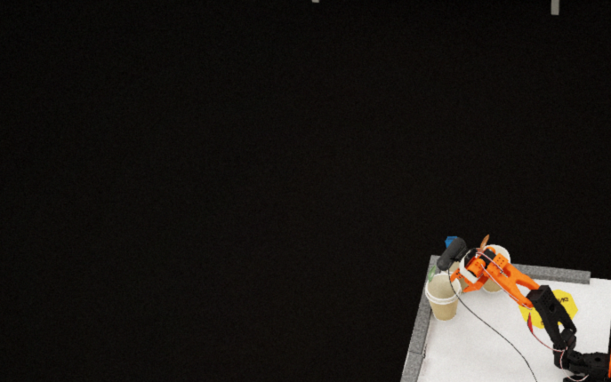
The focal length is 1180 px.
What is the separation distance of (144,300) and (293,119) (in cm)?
97.6

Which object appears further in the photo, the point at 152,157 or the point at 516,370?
the point at 152,157

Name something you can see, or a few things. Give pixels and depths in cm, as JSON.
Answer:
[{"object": "beige paper cup", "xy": [450, 306], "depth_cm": 276.2}]

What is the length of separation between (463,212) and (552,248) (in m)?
0.34

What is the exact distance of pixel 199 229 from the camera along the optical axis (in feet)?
13.64

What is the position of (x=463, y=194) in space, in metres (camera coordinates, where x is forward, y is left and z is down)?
(4.106, -0.549, 0.011)

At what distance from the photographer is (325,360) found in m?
3.68

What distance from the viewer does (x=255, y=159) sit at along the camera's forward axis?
4.37 m

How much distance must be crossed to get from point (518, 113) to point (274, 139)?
2.979 ft

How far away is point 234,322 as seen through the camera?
383.9cm

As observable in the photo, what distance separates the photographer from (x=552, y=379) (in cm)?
265.9

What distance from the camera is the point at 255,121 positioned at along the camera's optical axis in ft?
14.85

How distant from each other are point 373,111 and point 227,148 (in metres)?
0.57

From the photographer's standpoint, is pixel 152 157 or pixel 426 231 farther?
pixel 152 157

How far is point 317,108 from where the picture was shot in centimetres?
452.9

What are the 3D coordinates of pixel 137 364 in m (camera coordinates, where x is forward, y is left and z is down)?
(3.768, 0.536, 0.554)

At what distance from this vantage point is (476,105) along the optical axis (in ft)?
14.51

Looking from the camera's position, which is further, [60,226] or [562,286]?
[60,226]
